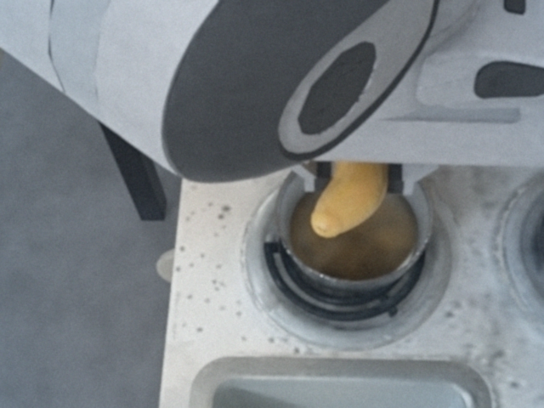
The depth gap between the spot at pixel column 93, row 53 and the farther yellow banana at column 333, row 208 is 21.0 centimetres.
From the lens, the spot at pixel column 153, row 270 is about 134.4 centimetres away.
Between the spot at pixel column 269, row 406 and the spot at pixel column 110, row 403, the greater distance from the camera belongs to the spot at pixel column 110, row 403.
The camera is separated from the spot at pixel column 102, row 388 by 126.0 centimetres.
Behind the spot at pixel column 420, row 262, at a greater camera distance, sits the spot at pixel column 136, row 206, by 81.7 centimetres.
